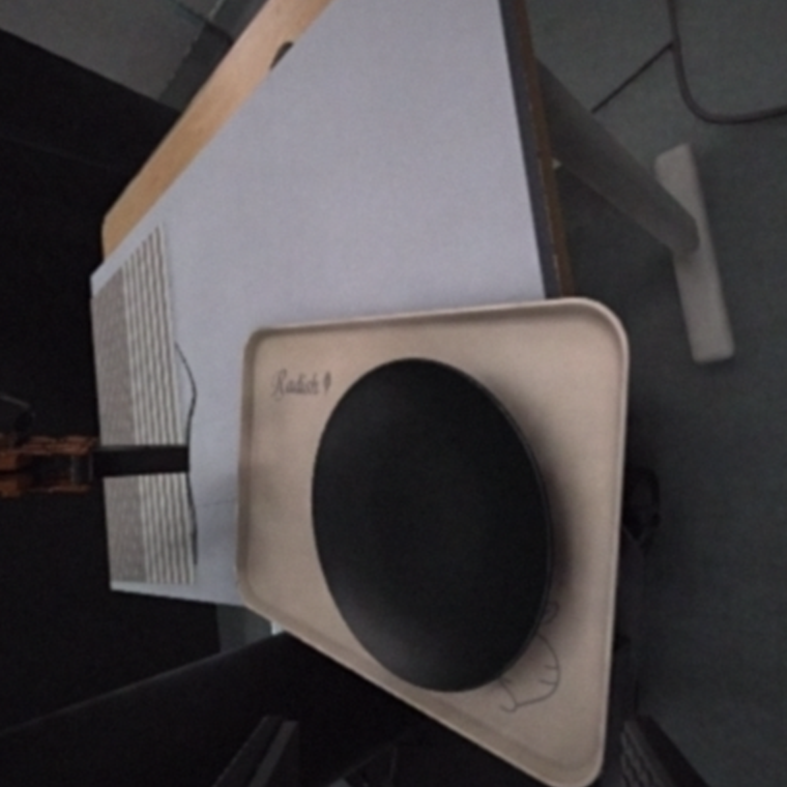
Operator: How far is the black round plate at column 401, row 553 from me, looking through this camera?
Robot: about 35.4 cm
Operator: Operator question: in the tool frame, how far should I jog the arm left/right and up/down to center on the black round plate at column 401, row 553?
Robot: 3.5 cm left, then 1.6 cm down
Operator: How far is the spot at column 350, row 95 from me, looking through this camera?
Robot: about 40.5 cm
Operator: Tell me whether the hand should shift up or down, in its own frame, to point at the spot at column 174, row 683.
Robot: down
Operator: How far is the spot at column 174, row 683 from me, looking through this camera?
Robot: about 43.7 cm
